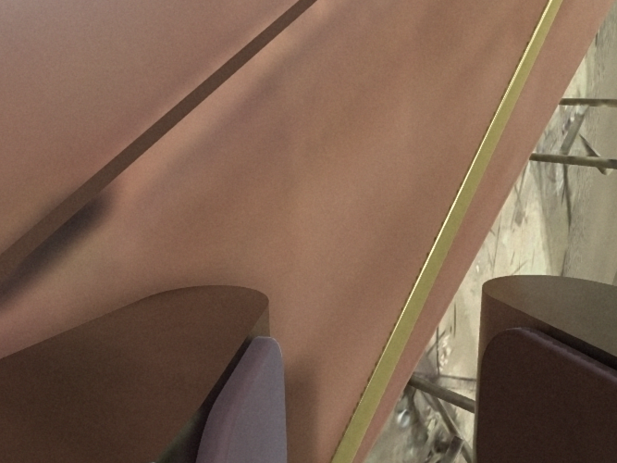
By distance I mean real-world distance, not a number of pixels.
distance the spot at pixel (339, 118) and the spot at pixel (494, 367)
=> Straight line: 6.3 cm.
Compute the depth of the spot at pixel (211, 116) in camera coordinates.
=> Roughly 7.8 cm from the viewpoint.
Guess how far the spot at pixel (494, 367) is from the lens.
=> The spot at pixel (494, 367) sits about 6.3 cm away.
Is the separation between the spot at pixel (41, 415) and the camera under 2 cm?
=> no
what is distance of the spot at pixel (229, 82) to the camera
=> The camera is 8.0 cm from the spot at pixel (229, 82).
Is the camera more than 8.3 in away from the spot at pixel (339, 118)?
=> no
